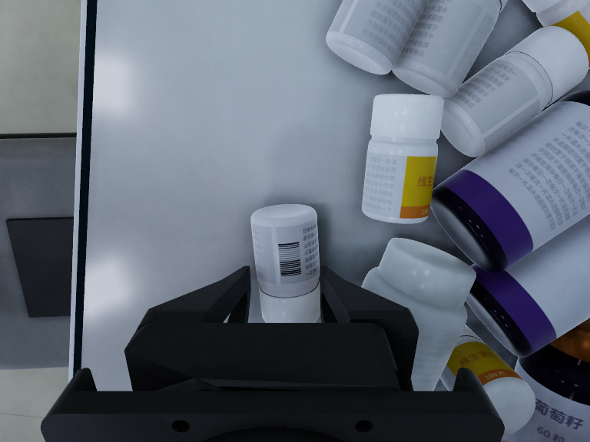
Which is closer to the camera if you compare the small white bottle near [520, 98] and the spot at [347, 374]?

the spot at [347, 374]

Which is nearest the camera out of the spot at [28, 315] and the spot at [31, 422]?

the spot at [28, 315]

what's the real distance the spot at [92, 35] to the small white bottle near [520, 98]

179 mm

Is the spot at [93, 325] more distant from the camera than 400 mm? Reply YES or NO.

NO

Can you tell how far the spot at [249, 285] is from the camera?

180 mm

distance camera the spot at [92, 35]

157 mm

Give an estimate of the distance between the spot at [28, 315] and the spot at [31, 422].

525 mm

